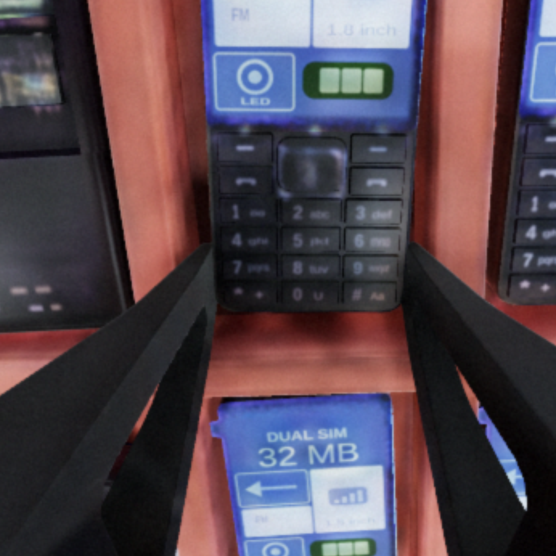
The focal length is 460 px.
Pixel (455, 380) nearer to the lens than the black phone at (351, 13)? Answer yes or no.
No

Is distance camera to pixel (227, 142) smaller than 20 centimetres? Answer yes or no.
Yes

How much deeper does pixel (444, 77) sit in the image than pixel (545, 513)?
2.4 centimetres

Which is at less depth: pixel (453, 246) or pixel (262, 24)?
Pixel (262, 24)

Estimate the distance from the camera to pixel (209, 122).
9.5 centimetres

how far is it the black phone at (351, 13) to pixel (444, 77)
2.4 centimetres

